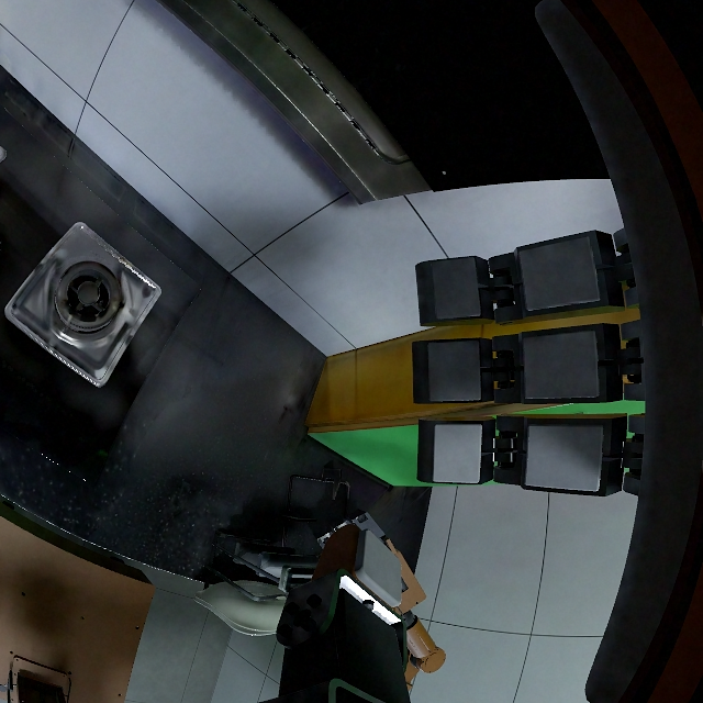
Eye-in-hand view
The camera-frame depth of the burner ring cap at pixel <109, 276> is 16.9 inches.
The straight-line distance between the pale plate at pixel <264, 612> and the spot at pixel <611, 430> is 19.1 inches.
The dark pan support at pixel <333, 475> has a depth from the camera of 28.1 inches.
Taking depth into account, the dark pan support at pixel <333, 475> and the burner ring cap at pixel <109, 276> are 22.7 inches apart.
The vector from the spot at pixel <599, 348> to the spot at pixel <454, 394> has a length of 2.6 inches.
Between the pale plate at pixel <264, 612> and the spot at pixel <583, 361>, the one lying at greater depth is the pale plate at pixel <264, 612>.
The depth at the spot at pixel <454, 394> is 5.7 inches.
